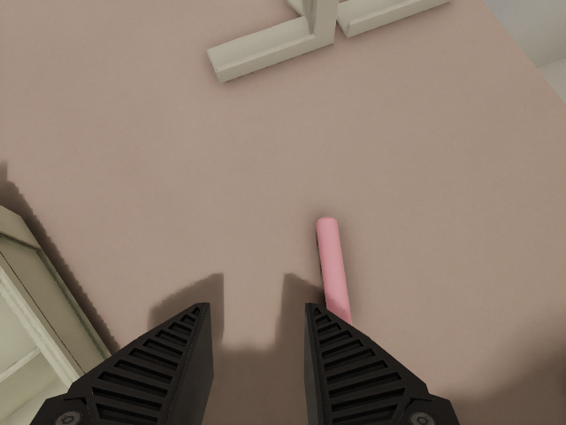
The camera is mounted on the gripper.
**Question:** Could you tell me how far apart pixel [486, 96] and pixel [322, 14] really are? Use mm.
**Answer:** That's roughly 106 mm.

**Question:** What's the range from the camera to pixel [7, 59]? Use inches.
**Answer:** 10.5 in from the camera.

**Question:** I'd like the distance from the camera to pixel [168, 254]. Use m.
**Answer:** I'd say 0.226 m.

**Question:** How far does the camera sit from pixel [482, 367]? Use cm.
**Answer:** I'd say 20.7 cm.

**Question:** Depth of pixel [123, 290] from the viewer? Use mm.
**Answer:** I'd estimate 220 mm.

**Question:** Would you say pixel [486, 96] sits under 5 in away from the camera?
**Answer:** nope

